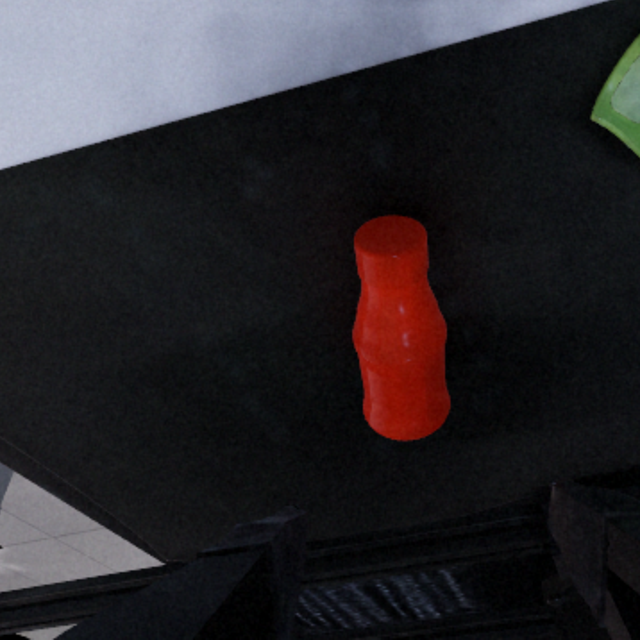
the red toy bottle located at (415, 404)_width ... 0.027 meters.
